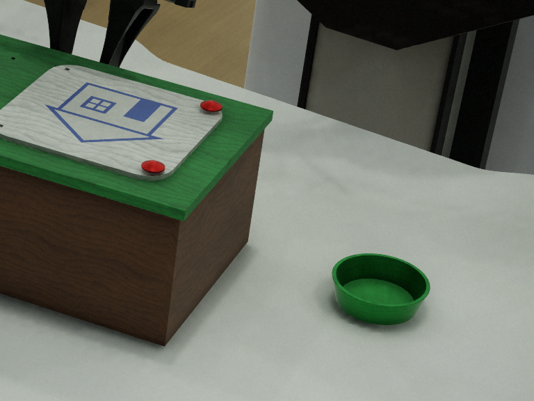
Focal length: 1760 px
Q1. Guess how far the drawing is from the lens. [cm] A rough figure will do. Digits only.
A1. 124

Q2. Looking at the picture, what's the actual width of the dish, in cm? A rough figure will do. Digits only.
A2. 7

Q3. How far is the dish at (374, 299) to the drawing at (54, 106), in cm? A rough figure will do. Digits only.
A3. 27

